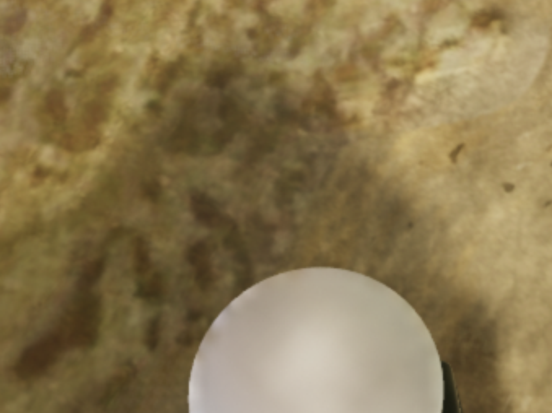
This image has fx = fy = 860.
From where the picture was taken, the spot at pixel (38, 329) is about 0.220 m away.
From where the picture was taken, the spot at pixel (222, 363) is about 0.108 m away.
The real-world distance between the spot at pixel (380, 220) and the spot at pixel (503, 20) is approximately 0.073 m.
Looking at the spot at pixel (370, 249) and the spot at pixel (341, 391), the one further back is the spot at pixel (370, 249).
Judging by eye, the spot at pixel (503, 20) is 0.244 m from the camera.
The distance from the camera to the spot at pixel (380, 220) is 0.222 m.
Measured from the camera, the spot at pixel (362, 155) is 0.231 m away.
